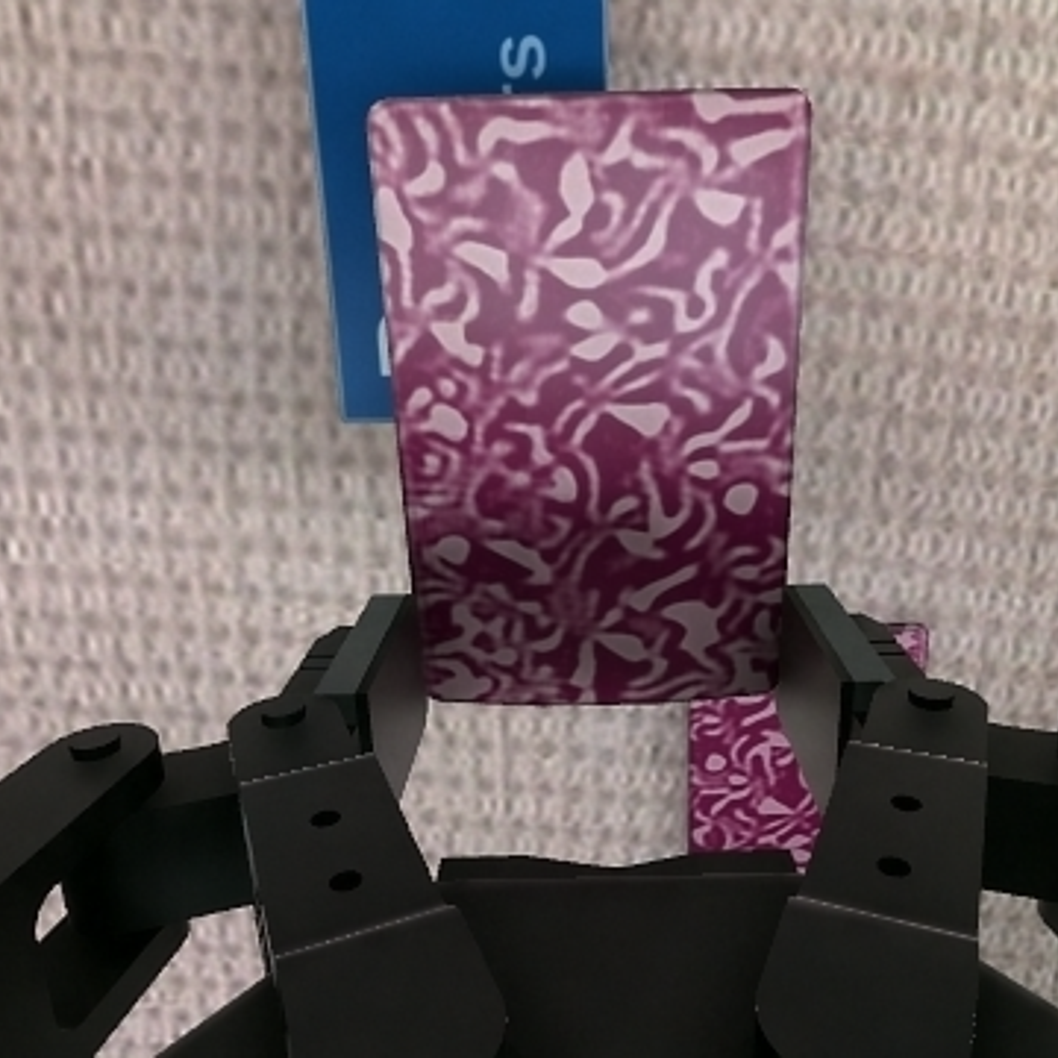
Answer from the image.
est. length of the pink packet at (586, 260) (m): 0.086
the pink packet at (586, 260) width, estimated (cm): 5.6
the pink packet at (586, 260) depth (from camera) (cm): 12.8
